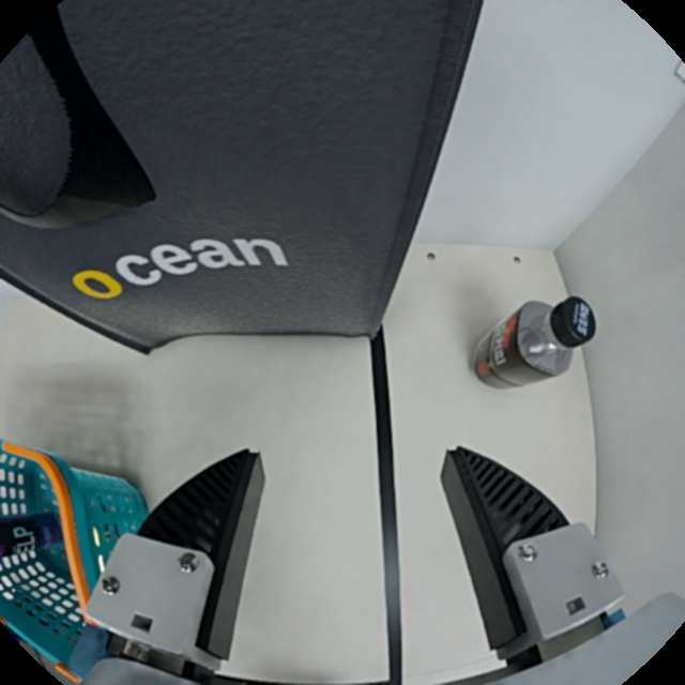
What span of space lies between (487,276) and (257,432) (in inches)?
14.05

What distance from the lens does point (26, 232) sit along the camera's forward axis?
9.7cm

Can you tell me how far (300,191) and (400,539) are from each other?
34.1cm

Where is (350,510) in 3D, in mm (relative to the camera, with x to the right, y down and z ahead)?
(9, 182, 297)

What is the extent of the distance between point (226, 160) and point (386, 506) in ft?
1.094

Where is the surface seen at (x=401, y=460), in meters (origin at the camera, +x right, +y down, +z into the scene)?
(0.065, 0.130, 0.313)

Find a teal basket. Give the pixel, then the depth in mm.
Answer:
[62,476], 151 mm

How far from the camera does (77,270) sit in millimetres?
141

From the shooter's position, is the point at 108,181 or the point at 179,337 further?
the point at 179,337

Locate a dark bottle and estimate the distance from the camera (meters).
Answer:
[539, 353], 0.219 meters

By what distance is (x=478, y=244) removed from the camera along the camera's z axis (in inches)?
15.50

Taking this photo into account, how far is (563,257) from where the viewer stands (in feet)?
1.232

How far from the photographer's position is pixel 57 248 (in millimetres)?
118

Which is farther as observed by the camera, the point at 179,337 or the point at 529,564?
the point at 179,337

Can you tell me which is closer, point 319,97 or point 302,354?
point 319,97

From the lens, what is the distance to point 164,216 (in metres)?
0.123

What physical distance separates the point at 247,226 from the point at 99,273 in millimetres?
115

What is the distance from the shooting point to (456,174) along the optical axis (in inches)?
10.57

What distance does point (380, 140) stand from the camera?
86mm
